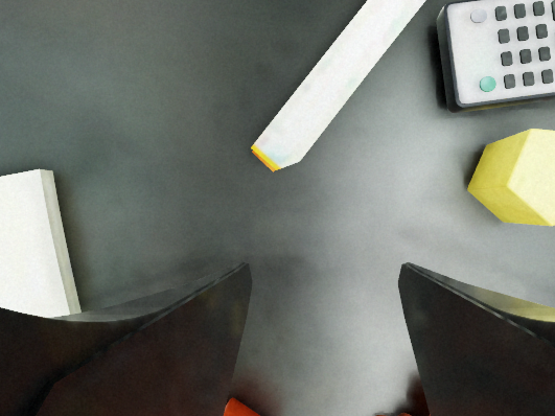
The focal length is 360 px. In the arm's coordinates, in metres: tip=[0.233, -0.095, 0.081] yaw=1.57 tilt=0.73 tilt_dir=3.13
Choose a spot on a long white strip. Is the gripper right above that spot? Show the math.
Long white strip: pixel (278, 142)
Going straight down, the gripper lands at: (322, 252)
Gap right in the image: about -0.022 m
Gap up in the image: about 0.055 m
Image right, in the arm's axes = (cos(yaw), sin(yaw)) = (cos(1.57), sin(1.57)) = (0.001, 1.000)
Image up, in the arm's axes = (-sin(yaw), cos(yaw)) = (-1.000, 0.001)
Move = gap right * image right + gap up * image up = -0.022 * (0.001, 1.000) + 0.055 * (-1.000, 0.001) = (-0.055, -0.022) m
Goal = tip + move = (0.233, -0.095) + (-0.055, -0.022) = (0.178, -0.117) m
Length of the move = sqrt((-0.055)^2 + (-0.022)^2) = 0.059 m
Lined up (within 0.02 m)? 0.059 >= 0.02, so no
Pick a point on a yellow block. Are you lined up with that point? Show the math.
Yellow block: pixel (523, 179)
Going straight down, the gripper lands at: (322, 252)
Gap right in the image: about 0.081 m
Gap up in the image: about 0.034 m
Image right, in the arm's axes = (cos(yaw), sin(yaw)) = (cos(1.57), sin(1.57)) = (0.001, 1.000)
Image up, in the arm's axes = (-sin(yaw), cos(yaw)) = (-1.000, 0.001)
Move = gap right * image right + gap up * image up = 0.081 * (0.001, 1.000) + 0.034 * (-1.000, 0.001) = (-0.034, 0.081) m
Goal = tip + move = (0.233, -0.095) + (-0.034, 0.081) = (0.199, -0.014) m
Length of the move = sqrt((-0.034)^2 + 0.081^2) = 0.088 m
Lined up (within 0.02 m)? 0.088 >= 0.02, so no
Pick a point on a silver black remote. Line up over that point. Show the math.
Silver black remote: pixel (544, 31)
Going straight down, the gripper lands at: (322, 252)
Gap right in the image: about 0.101 m
Gap up in the image: about 0.102 m
Image right, in the arm's axes = (cos(yaw), sin(yaw)) = (cos(1.57), sin(1.57)) = (0.001, 1.000)
Image up, in the arm's axes = (-sin(yaw), cos(yaw)) = (-1.000, 0.001)
Move = gap right * image right + gap up * image up = 0.101 * (0.001, 1.000) + 0.102 * (-1.000, 0.001) = (-0.102, 0.101) m
Goal = tip + move = (0.233, -0.095) + (-0.102, 0.101) = (0.131, 0.006) m
Length of the move = sqrt((-0.102)^2 + 0.101^2) = 0.144 m
Lined up before the move (within 0.02 m)? 0.144 >= 0.02, so no
